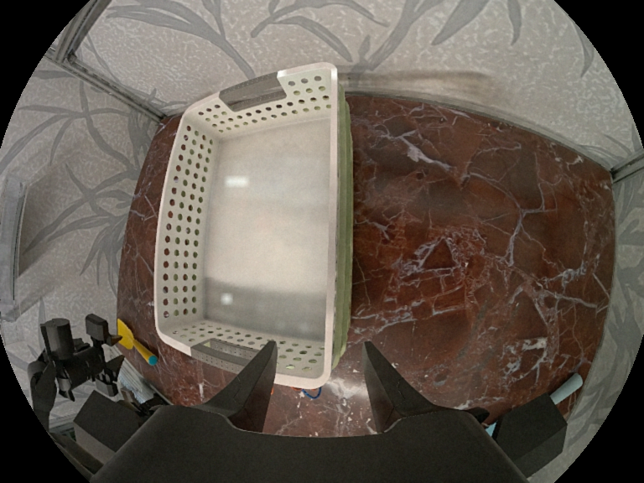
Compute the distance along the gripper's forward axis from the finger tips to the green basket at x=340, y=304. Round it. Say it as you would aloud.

six centimetres

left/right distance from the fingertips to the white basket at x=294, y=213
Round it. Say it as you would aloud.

left: three centimetres

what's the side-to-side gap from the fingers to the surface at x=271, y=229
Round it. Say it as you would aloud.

left: six centimetres

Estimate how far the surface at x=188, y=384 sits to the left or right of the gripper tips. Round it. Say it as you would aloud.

left: twenty-eight centimetres

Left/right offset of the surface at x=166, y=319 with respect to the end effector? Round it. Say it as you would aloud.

left: eighteen centimetres

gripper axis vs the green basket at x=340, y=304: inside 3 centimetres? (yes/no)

yes

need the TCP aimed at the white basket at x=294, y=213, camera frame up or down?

up

